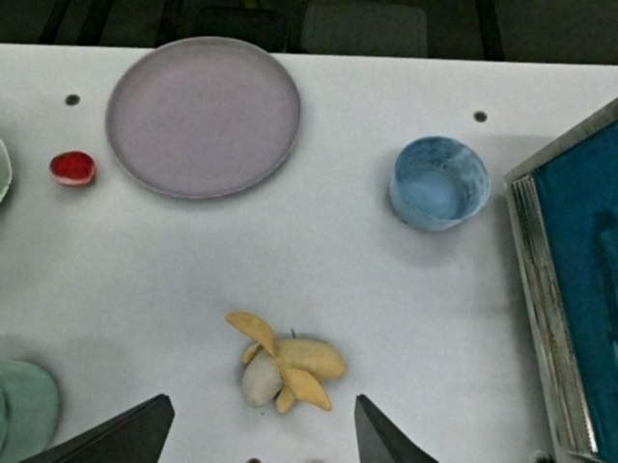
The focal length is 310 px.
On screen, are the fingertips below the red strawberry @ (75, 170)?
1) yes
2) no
1) yes
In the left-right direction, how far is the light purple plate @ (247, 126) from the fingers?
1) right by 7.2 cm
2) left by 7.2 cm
2) left by 7.2 cm
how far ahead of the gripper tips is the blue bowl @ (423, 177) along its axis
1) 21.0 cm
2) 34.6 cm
2) 34.6 cm
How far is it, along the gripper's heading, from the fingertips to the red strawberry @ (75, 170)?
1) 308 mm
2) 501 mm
1) 308 mm
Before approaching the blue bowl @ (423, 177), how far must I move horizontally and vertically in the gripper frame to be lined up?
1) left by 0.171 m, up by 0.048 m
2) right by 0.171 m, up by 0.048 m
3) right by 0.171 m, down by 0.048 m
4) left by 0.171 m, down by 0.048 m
3) right by 0.171 m, down by 0.048 m
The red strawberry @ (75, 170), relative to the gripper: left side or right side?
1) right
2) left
2) left
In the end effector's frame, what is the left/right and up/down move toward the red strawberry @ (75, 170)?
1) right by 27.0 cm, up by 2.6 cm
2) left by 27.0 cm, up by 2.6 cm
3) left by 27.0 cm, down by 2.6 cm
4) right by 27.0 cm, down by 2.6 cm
3) left by 27.0 cm, down by 2.6 cm
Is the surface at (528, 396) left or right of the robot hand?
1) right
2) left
1) right
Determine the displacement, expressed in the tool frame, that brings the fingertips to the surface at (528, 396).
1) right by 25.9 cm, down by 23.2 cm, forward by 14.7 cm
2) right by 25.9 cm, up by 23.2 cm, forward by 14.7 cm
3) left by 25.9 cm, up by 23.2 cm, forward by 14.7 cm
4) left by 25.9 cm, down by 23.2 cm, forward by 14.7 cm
1) right by 25.9 cm, down by 23.2 cm, forward by 14.7 cm
